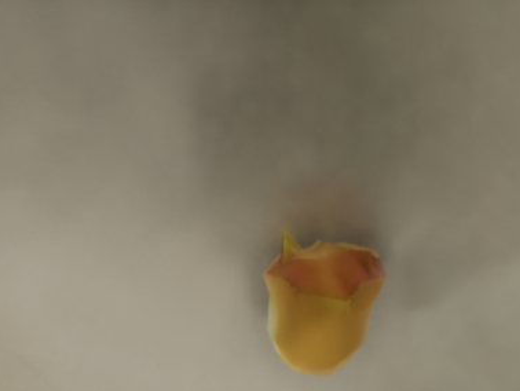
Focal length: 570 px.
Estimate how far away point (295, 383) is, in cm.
19.6
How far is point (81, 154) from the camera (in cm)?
14.7
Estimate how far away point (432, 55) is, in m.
0.13
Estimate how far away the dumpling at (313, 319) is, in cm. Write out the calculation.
Physical size ~ 3.7 cm
Edge pixels: (300, 373), (332, 243)
Size in pixels = sqrt((332 - 300)**2 + (373 - 243)**2) = 134 px
Depth = focal length * physical size / size in pixels = 570 * 3.7 / 134 = 15.7 cm
